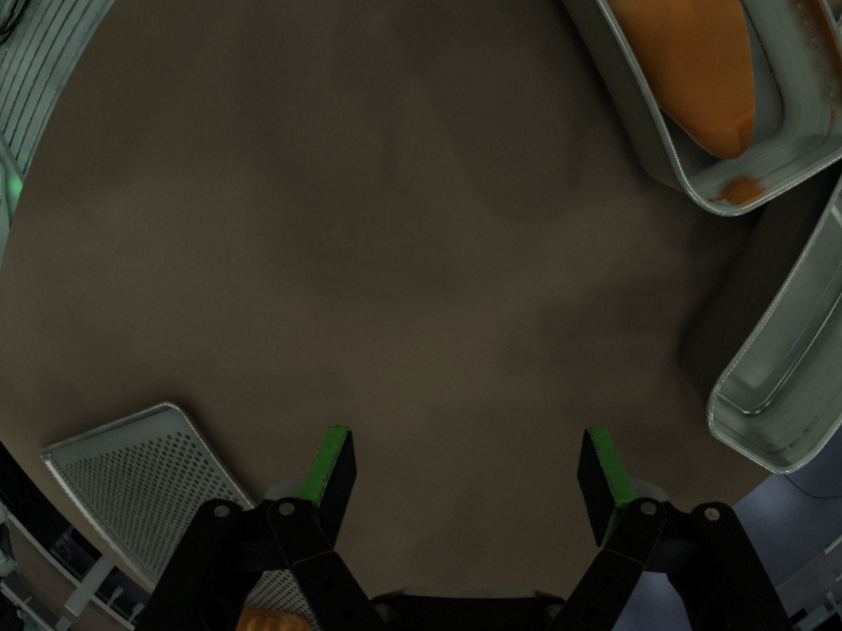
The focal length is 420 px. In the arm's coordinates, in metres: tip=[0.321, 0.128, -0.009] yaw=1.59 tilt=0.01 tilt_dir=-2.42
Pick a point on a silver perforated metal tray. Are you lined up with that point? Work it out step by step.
Silver perforated metal tray: at (165, 423)
Spot straight below the gripper: (467, 346)
Gap right in the image ≈ -0.228 m
Gap up in the image ≈ -0.079 m
Image right, in the arm's axes = (cos(yaw), sin(yaw)) = (cos(1.59), sin(1.59)) = (-0.019, 1.000)
Image up, in the arm's axes = (-sin(yaw), cos(yaw)) = (-1.000, -0.019)
Move = gap right × image right + gap up × image up = -0.228 × (-0.019, 1.000) + (-0.079) × (-1.000, -0.019) = (0.083, -0.226) m
Goal = tip + move = (0.321, 0.128) + (0.083, -0.226) = (0.404, -0.098) m
Length of the move = √(0.083² + (-0.226)²) = 0.241 m
Lined up (within 0.02 m)? 0.241 ≥ 0.02, so no
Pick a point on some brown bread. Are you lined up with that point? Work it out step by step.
Brown bread: at (267, 630)
Spot straight below the gripper: (467, 346)
Gap right in the image ≈ -0.201 m
Gap up in the image ≈ -0.336 m
Image right, in the arm's axes = (cos(yaw), sin(yaw)) = (cos(1.59), sin(1.59)) = (-0.019, 1.000)
Image up, in the arm's axes = (-sin(yaw), cos(yaw)) = (-1.000, -0.019)
Move = gap right × image right + gap up × image up = -0.201 × (-0.019, 1.000) + (-0.336) × (-1.000, -0.019) = (0.340, -0.195) m
Goal = tip + move = (0.321, 0.128) + (0.340, -0.195) = (0.661, -0.067) m
Length of the move = √(0.340² + (-0.195)²) = 0.392 m
Lined up (within 0.02 m)? 0.392 ≥ 0.02, so no
